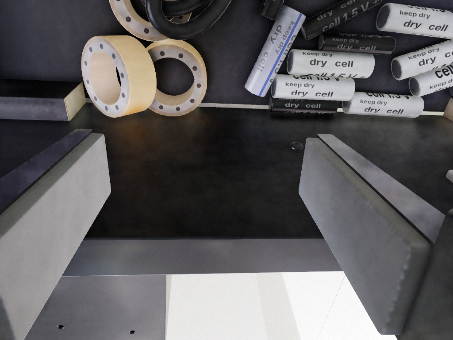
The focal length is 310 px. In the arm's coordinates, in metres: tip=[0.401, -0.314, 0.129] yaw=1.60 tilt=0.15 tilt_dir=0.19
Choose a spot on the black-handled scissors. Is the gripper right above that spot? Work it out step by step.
Black-handled scissors: pixel (198, 28)
Going straight down, the gripper lands at: (202, 69)
Offset right in the image ≈ -0.002 m
Offset up in the image ≈ 0.024 m
Image right, in the arm's axes = (cos(yaw), sin(yaw)) = (cos(1.60), sin(1.60)) = (-0.029, 1.000)
Image up, in the arm's axes = (-sin(yaw), cos(yaw)) = (-1.000, -0.029)
Move = offset right × image right + offset up × image up = -0.002 × (-0.029, 1.000) + 0.024 × (-1.000, -0.029) = (-0.024, -0.003) m
New position = tip + move = (0.401, -0.314) + (-0.024, -0.003) = (0.377, -0.317) m
Distance to move = √((-0.024)² + (-0.003)²) = 0.024 m
Lined up (within 0.02 m)? 0.024 ≥ 0.02, so no
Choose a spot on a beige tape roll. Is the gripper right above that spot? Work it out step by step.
Beige tape roll: pixel (187, 100)
Going straight down, the gripper lands at: (202, 69)
Offset right in the image ≈ -0.009 m
Offset up in the image ≈ -0.018 m
Image right, in the arm's axes = (cos(yaw), sin(yaw)) = (cos(1.60), sin(1.60)) = (-0.029, 1.000)
Image up, in the arm's axes = (-sin(yaw), cos(yaw)) = (-1.000, -0.029)
Move = offset right × image right + offset up × image up = -0.009 × (-0.029, 1.000) + (-0.018) × (-1.000, -0.029) = (0.018, -0.008) m
New position = tip + move = (0.401, -0.314) + (0.018, -0.008) = (0.419, -0.322) m
Distance to move = √(0.018² + (-0.008)²) = 0.01970 m
Lined up (within 0.02 m)? 0.01970 < 0.02, so yes
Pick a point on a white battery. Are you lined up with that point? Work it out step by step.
White battery: pixel (262, 80)
Going straight down, the gripper lands at: (202, 69)
Offset right in the image ≈ 0.036 m
Offset up in the image ≈ -0.007 m
Image right, in the arm's axes = (cos(yaw), sin(yaw)) = (cos(1.60), sin(1.60)) = (-0.029, 1.000)
Image up, in the arm's axes = (-sin(yaw), cos(yaw)) = (-1.000, -0.029)
Move = offset right × image right + offset up × image up = 0.036 × (-0.029, 1.000) + (-0.007) × (-1.000, -0.029) = (0.006, 0.036) m
New position = tip + move = (0.401, -0.314) + (0.006, 0.036) = (0.407, -0.278) m
Distance to move = √(0.006² + 0.036²) = 0.036 m
Lined up (within 0.02 m)? 0.036 ≥ 0.02, so no
